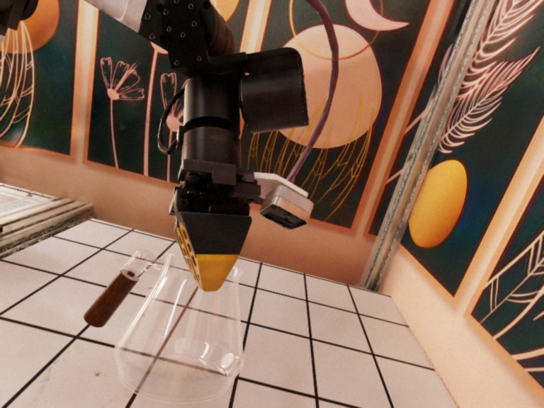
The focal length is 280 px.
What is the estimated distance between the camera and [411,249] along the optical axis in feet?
1.951

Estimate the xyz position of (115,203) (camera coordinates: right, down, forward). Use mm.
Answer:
(-393, -1, 702)

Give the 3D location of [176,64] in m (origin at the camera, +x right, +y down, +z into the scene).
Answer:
(-0.085, -0.124, 0.248)

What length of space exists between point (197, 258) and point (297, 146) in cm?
47.4

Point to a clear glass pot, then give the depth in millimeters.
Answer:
(199, 341), 221 millimeters

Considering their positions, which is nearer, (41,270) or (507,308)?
(507,308)

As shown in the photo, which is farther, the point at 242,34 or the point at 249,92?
the point at 242,34

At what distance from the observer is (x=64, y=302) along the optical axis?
1.264 ft

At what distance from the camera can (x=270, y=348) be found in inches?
15.58

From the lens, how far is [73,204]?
0.679 meters

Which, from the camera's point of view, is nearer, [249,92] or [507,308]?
[249,92]

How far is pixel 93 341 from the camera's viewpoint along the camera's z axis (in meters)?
0.338

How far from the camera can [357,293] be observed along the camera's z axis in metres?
0.605

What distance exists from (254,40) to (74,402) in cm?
64.5

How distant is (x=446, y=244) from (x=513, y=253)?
13.1 centimetres

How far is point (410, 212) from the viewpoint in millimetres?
639

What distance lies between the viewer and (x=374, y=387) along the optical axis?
14.82 inches

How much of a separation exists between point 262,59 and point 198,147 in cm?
10.0
